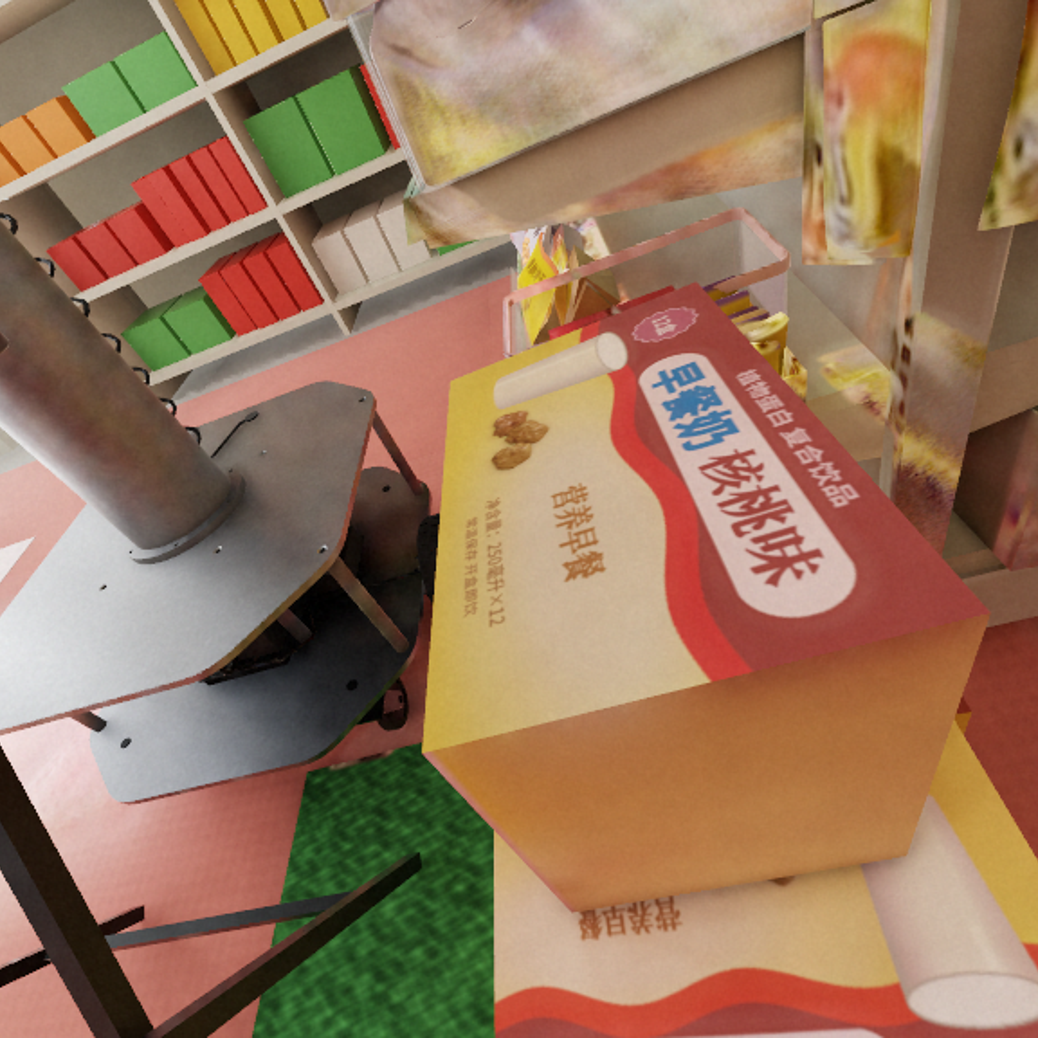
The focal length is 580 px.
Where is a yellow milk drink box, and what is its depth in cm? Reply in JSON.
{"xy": [718, 561], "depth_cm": 20.3}
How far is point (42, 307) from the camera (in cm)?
63.4
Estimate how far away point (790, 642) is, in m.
0.172
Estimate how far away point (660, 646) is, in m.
0.188
